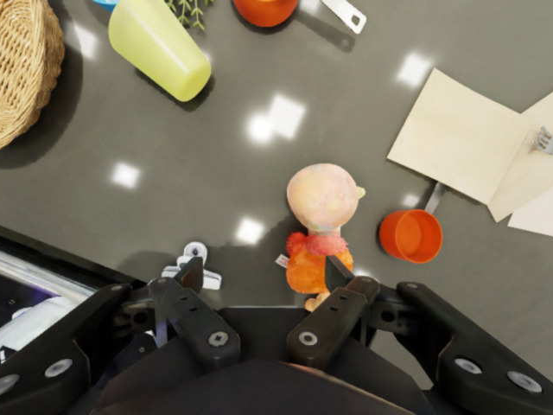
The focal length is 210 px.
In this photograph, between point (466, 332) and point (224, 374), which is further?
point (466, 332)

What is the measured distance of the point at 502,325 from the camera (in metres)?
0.380

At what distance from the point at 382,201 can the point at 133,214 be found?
1.210 ft

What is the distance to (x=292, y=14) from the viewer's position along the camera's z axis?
26.9cm

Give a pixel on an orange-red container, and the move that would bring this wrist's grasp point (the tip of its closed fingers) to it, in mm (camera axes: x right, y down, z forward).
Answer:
[425,238], offset (225, 2, 160)

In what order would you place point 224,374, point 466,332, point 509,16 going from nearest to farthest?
point 224,374 → point 466,332 → point 509,16

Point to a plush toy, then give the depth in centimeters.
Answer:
(327, 201), 24.0 centimeters

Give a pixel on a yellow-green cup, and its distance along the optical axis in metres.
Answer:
[149, 41], 0.203 metres

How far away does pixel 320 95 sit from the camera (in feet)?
0.948

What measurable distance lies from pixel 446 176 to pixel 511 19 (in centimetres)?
21.3

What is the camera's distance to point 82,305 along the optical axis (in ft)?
0.256

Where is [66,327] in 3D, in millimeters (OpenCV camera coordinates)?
(-70, 40, 66)

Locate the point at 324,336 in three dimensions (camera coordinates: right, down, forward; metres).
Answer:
(0.013, 0.037, 0.061)

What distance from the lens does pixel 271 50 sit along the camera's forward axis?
0.274m

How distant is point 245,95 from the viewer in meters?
0.281

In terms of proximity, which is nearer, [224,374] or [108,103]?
[224,374]

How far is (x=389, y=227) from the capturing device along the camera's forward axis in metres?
0.298

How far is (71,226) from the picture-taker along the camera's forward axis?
0.963 ft

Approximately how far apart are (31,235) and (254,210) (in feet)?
1.093

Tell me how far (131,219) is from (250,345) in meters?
0.314

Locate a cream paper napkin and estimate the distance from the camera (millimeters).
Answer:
[442, 115], 302 millimeters
